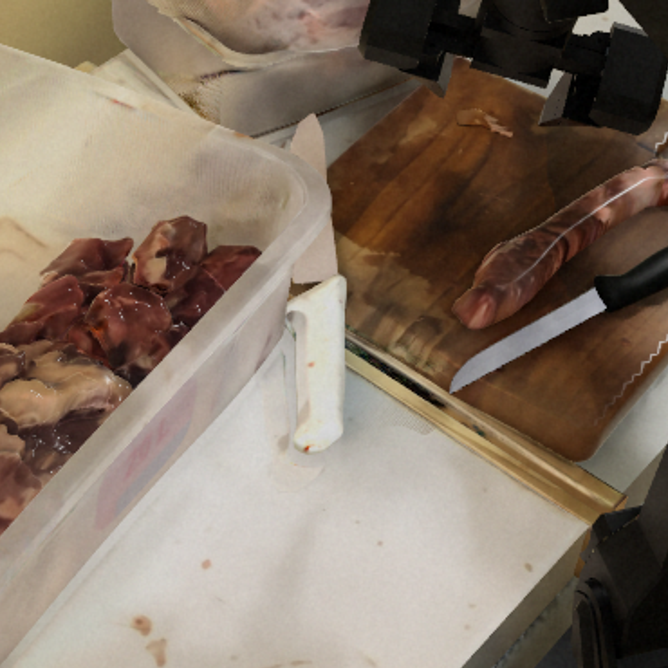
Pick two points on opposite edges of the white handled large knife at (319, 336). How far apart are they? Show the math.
Real size ~ 3.9 cm
Edge pixels: (292, 336), (344, 337)
Size in the image = sqrt((344 - 292)**2 + (337 - 336)**2) = 52 px
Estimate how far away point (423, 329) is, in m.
1.182
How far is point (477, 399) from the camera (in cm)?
116.5
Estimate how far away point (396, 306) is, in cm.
119.4
